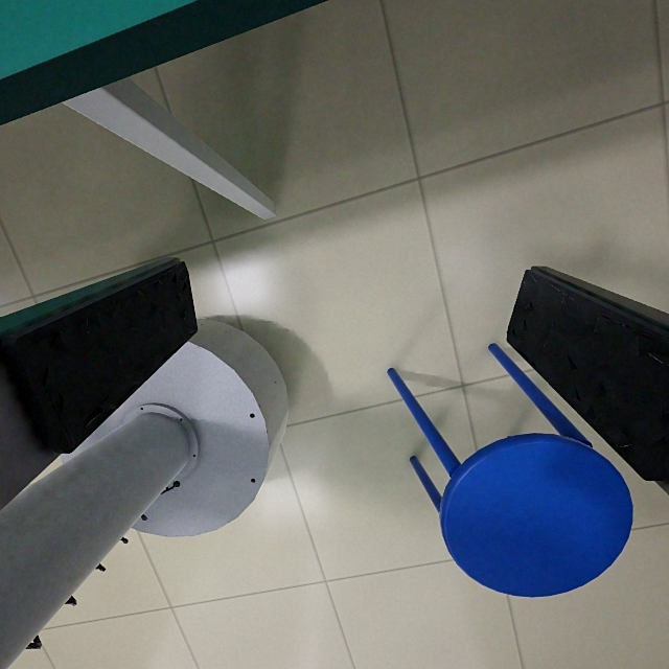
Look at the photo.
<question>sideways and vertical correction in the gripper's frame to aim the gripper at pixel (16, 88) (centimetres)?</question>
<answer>Go 18.6 cm to the left and 7.9 cm up.</answer>
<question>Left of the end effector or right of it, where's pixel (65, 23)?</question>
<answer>From what I can see, left.</answer>
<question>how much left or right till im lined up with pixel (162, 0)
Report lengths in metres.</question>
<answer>0.094 m to the left or so.</answer>
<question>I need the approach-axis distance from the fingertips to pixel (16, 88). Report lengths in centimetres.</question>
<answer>Looks like 11.8 cm.</answer>
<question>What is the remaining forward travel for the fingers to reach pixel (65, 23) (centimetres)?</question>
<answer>Approximately 11.5 cm.</answer>
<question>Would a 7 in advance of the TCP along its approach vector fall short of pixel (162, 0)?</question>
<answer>Nope.</answer>
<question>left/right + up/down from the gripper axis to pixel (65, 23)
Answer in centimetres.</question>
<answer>The in-plane displacement from the gripper axis to pixel (65, 23) amounts to 14.6 cm to the left and 10.4 cm up.</answer>
